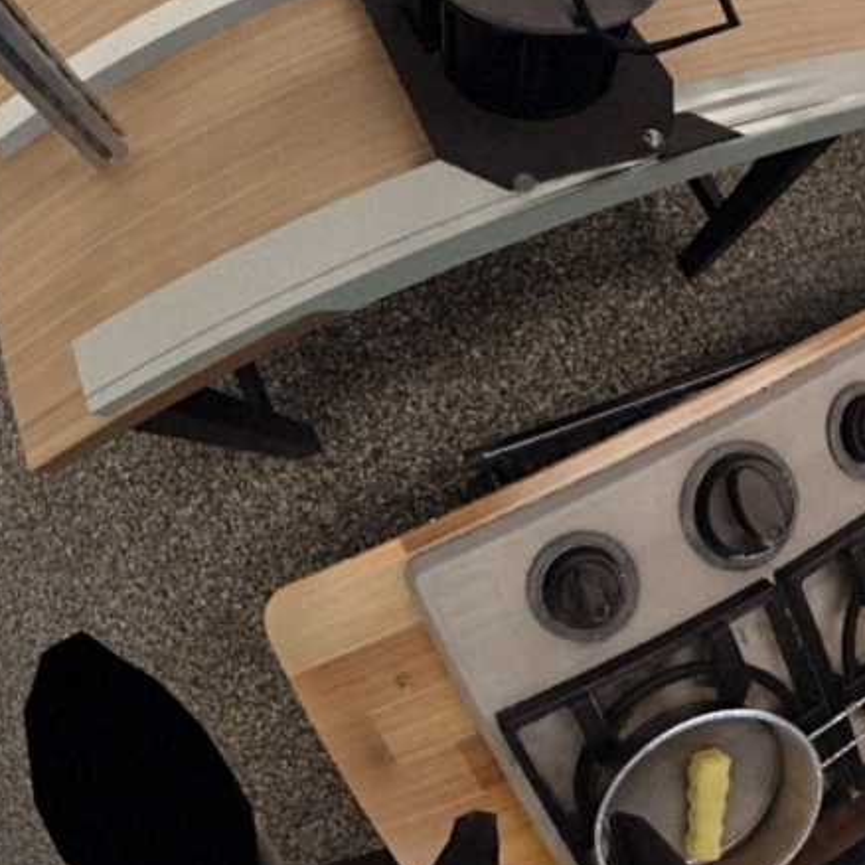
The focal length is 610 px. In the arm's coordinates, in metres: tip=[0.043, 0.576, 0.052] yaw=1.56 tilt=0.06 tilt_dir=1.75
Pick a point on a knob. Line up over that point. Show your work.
Knob: at (741, 492)
Where the gripper would land: (529, 724)
Gap right in the picture ~ 0.086 m
Gap up in the picture ~ 0.102 m
Picture right, in the arm's axes = (cos(yaw), sin(yaw)) = (cos(1.56), sin(1.56)) = (0.011, 1.000)
Picture up, in the arm's axes = (-sin(yaw), cos(yaw)) = (-1.000, 0.011)
Move = gap right * picture right + gap up * picture up = 0.086 * (0.011, 1.000) + 0.102 * (-1.000, 0.011) = (-0.101, 0.087) m
Target = tip + move = (0.043, 0.576) + (-0.101, 0.087) = (-0.058, 0.663) m
Length of the move = sqrt((-0.101)**2 + 0.087**2) = 0.133 m
Lined up already (within 0.02 m)? 0.133 >= 0.02, so no
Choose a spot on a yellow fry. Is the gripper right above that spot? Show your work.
Yellow fry: at (711, 796)
Where the gripper would land: (529, 724)
Gap right in the picture ~ 0.073 m
Gap up in the picture ~ -0.025 m
Picture right, in the arm's axes = (cos(yaw), sin(yaw)) = (cos(1.56), sin(1.56)) = (0.011, 1.000)
Picture up, in the arm's axes = (-sin(yaw), cos(yaw)) = (-1.000, 0.011)
Move = gap right * picture right + gap up * picture up = 0.073 * (0.011, 1.000) + (-0.025) * (-1.000, 0.011) = (0.026, 0.073) m
Target = tip + move = (0.043, 0.576) + (0.026, 0.073) = (0.069, 0.649) m
Length of the move = sqrt(0.026**2 + 0.073**2) = 0.077 m
Lined up (within 0.02 m)? 0.077 >= 0.02, so no
